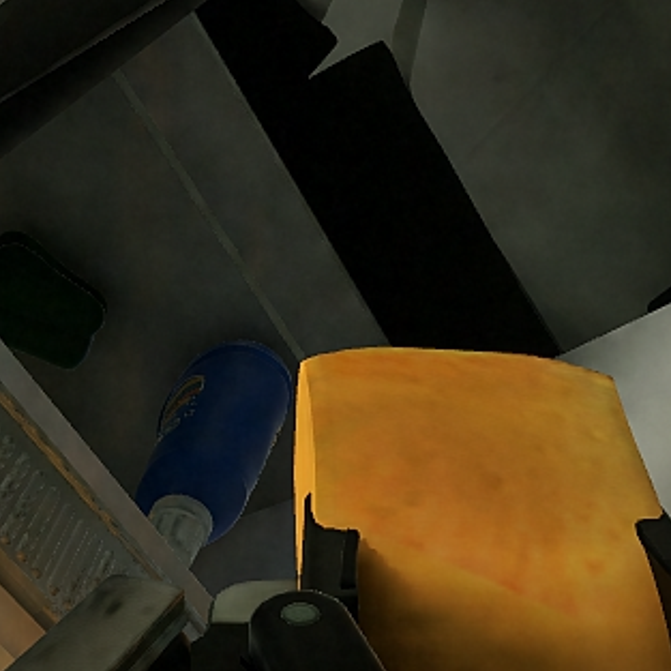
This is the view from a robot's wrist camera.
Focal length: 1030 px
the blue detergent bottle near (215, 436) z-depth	41.6 cm
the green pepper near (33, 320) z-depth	44.6 cm
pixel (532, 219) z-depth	109.2 cm
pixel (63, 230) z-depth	46.8 cm
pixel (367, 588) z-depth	13.7 cm
